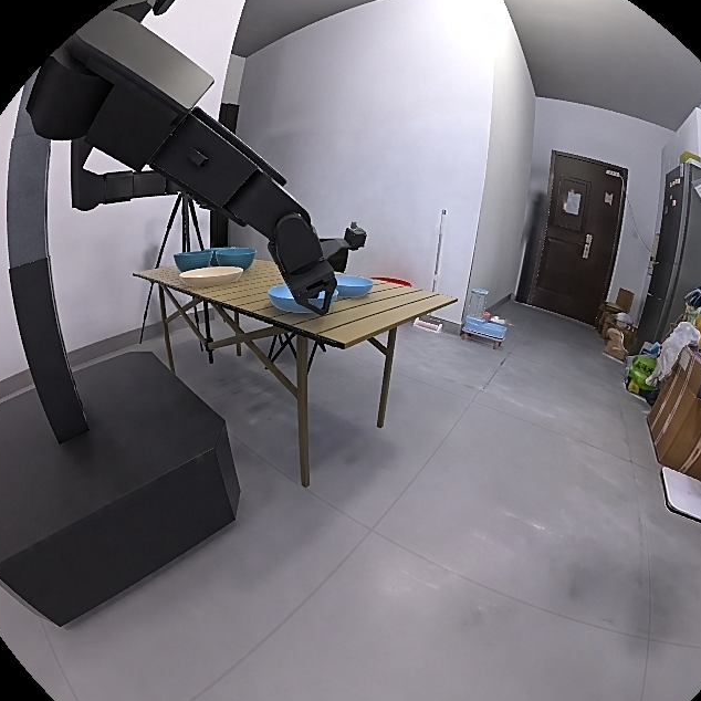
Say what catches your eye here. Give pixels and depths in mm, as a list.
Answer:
- cream plate (196,281): 724 mm

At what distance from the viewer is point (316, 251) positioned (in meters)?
0.405

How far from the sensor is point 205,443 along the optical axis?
1.646 feet

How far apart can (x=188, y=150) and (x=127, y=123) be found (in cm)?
7.4

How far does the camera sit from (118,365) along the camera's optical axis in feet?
2.445

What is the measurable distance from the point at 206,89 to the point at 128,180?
0.632 metres

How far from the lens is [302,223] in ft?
1.196

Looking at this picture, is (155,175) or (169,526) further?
(155,175)

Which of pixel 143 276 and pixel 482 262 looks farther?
pixel 482 262

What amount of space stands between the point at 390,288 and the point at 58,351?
31.45 inches

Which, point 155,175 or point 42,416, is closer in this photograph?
point 42,416

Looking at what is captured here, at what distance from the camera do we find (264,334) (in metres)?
0.647

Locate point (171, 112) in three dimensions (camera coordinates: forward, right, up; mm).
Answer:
(183, -154, 205)

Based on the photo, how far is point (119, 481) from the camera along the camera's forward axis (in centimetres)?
38.4

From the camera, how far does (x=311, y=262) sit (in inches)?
16.83

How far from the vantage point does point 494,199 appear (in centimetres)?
184.7

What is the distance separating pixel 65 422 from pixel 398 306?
0.743m

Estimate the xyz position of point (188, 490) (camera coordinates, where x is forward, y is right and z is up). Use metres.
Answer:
(0.465, -0.291, -0.239)
